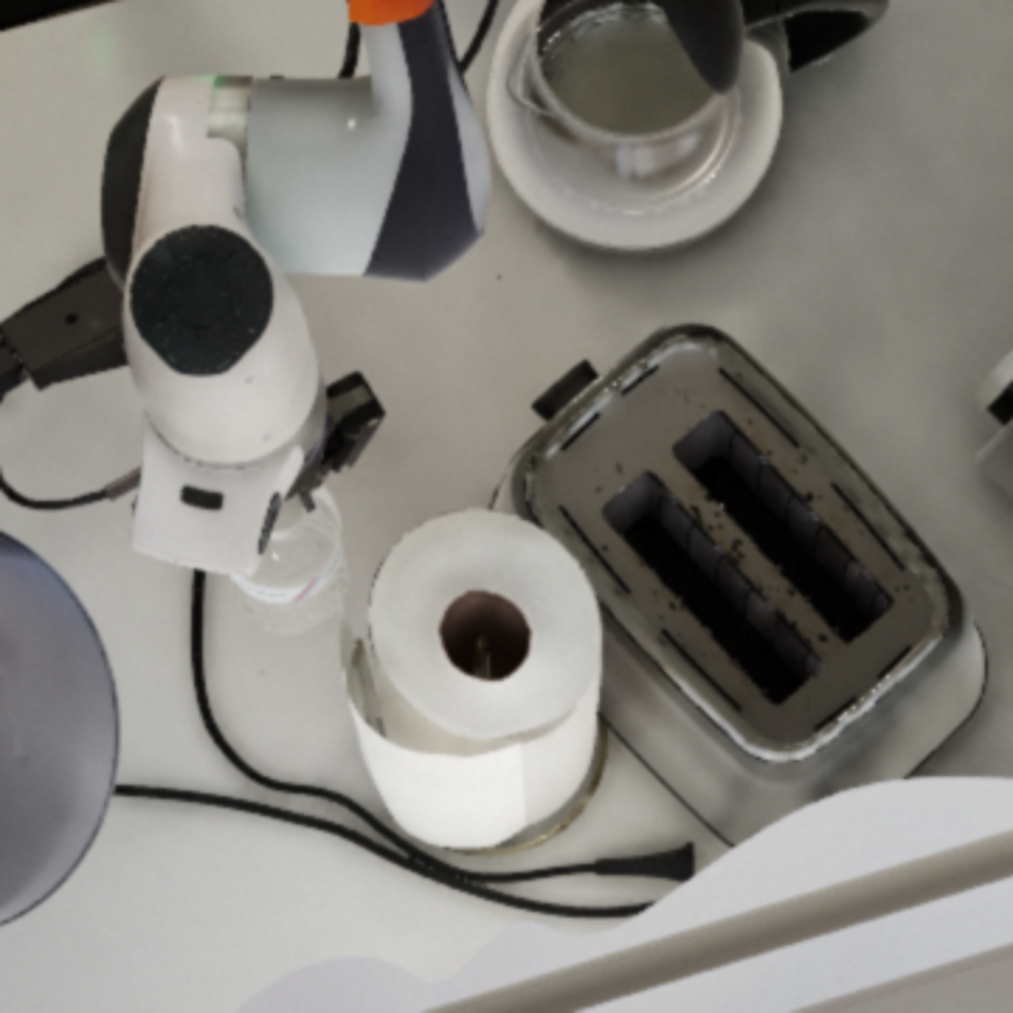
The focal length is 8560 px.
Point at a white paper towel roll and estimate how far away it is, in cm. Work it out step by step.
Position in the image: (510, 606)
Endpoints: (374, 665), (601, 665)
Size in the image = 601 - 374 = 227 px
Physical size ≈ 11.4 cm
Depth = focal length · physical size / size in the image = 8560 · 11.4 / 227 = 429.9 cm
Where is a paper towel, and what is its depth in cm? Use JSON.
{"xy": [468, 783], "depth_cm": 437.9}
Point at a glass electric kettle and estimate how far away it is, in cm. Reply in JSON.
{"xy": [612, 111], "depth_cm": 462.3}
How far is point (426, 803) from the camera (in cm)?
445.7
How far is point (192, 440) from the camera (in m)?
4.166
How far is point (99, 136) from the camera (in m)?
4.635
